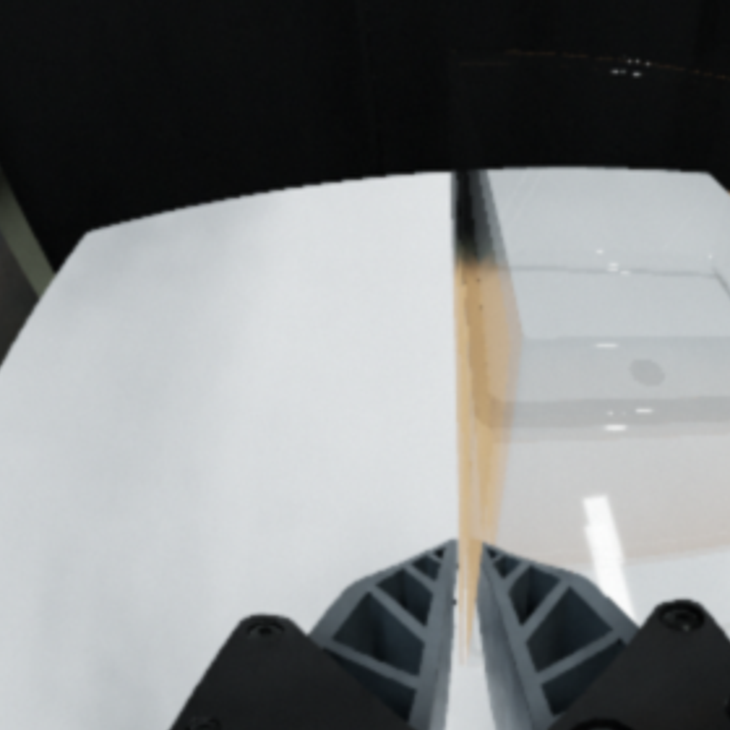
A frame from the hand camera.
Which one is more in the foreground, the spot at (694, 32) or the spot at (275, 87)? The spot at (694, 32)
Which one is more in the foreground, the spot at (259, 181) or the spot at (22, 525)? The spot at (22, 525)
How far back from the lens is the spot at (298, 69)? 1.19m
